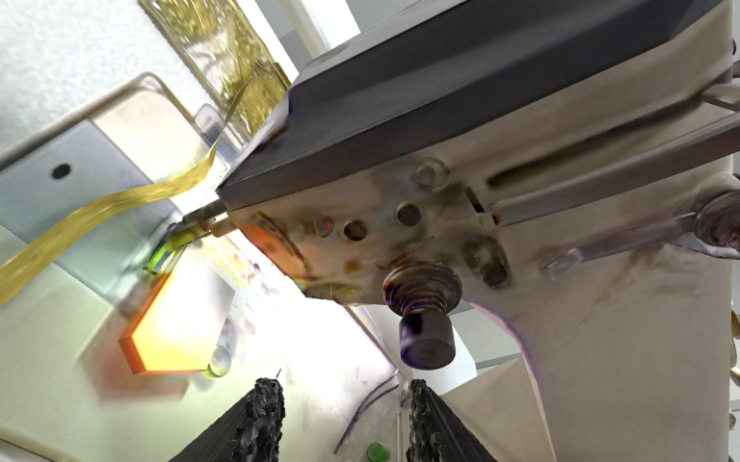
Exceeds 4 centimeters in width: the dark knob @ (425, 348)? no
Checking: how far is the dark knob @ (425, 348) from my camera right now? 11.0 centimeters
